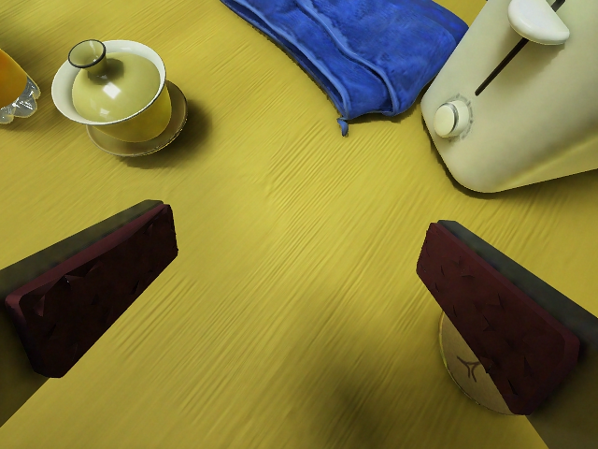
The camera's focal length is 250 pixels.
How far from the camera would you say the spot at pixel [392, 351] is (m)? Number only. Answer: 0.200
How far is the teacup lid near [121, 73] located from the spot at pixel [562, 287] (m)? Number only. Answer: 0.415
What's the depth to the teacup lid near [121, 73] (m)? Number only. Answer: 0.193
